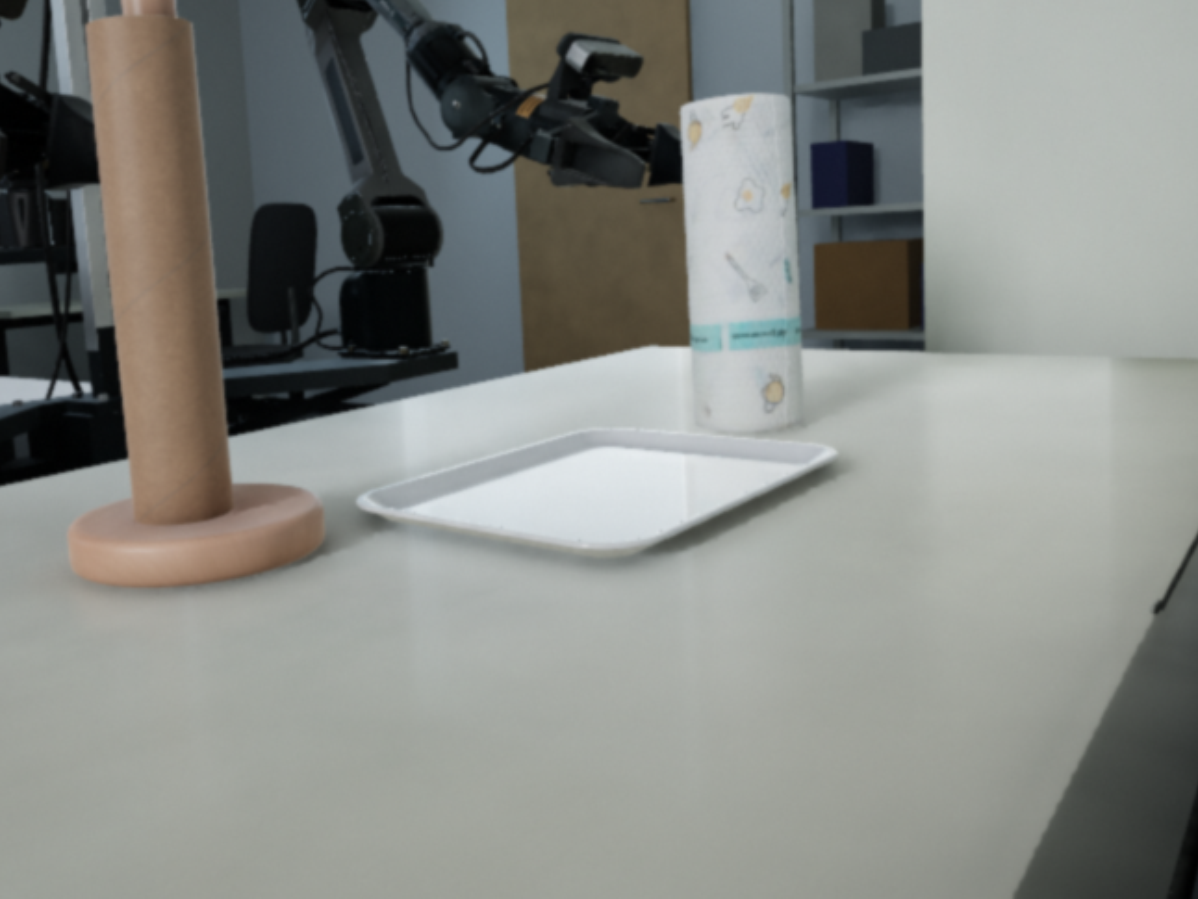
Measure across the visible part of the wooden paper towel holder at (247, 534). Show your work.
Physical size ~ 12.4 cm
Edges: (69, 553), (324, 520)
Size in the image = sqrt((324 - 69)**2 + (553 - 520)**2) = 257 px
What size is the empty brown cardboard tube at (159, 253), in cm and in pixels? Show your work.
Physical size ~ 24.4 cm
Edges: (138, 15), (183, 524)
Size in the image = sqrt((183 - 138)**2 + (524 - 15)**2) = 511 px
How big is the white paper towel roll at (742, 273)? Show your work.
Physical size ~ 24.8 cm
Edges: (735, 94), (750, 431)
Size in the image = sqrt((750 - 735)**2 + (431 - 94)**2) = 337 px
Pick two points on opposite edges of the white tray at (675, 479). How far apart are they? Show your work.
Physical size ~ 22.4 cm
Edges: (367, 493), (765, 493)
Size in the image = 765 - 367 = 398 px
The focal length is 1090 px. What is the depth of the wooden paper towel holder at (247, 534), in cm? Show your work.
Depth = focal length * physical size / size in the image = 1090 * 12.4 / 257 = 52.6 cm
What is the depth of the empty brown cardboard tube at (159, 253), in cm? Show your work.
Depth = focal length * physical size / size in the image = 1090 * 24.4 / 511 = 52.0 cm
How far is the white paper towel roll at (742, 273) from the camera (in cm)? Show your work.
Depth = focal length * physical size / size in the image = 1090 * 24.8 / 337 = 80.2 cm
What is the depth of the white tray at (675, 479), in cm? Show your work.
Depth = focal length * physical size / size in the image = 1090 * 22.4 / 398 = 61.3 cm
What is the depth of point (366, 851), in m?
0.278
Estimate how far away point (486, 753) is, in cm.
32.8
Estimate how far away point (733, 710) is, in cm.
34.7
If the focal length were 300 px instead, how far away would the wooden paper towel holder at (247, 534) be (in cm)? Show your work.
Depth = focal length * physical size / size in the image = 300 * 12.4 / 257 = 14.5 cm
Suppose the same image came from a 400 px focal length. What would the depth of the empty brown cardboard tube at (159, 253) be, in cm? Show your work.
Depth = focal length * physical size / size in the image = 400 * 24.4 / 511 = 19.1 cm
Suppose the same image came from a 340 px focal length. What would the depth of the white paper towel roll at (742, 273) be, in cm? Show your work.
Depth = focal length * physical size / size in the image = 340 * 24.8 / 337 = 25.0 cm
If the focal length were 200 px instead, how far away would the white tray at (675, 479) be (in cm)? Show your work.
Depth = focal length * physical size / size in the image = 200 * 22.4 / 398 = 11.3 cm
